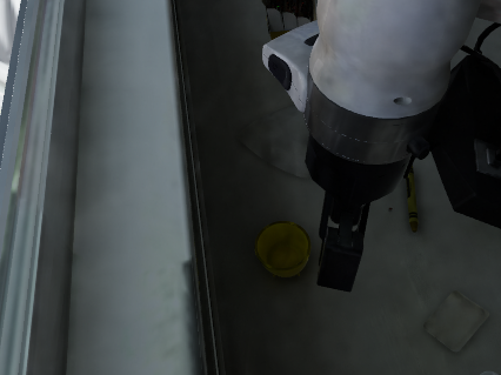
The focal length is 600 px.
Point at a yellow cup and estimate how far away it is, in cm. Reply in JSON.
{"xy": [286, 242], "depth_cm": 67.2}
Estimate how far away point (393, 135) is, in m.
0.373
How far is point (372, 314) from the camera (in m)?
0.604
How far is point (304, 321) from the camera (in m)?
0.616
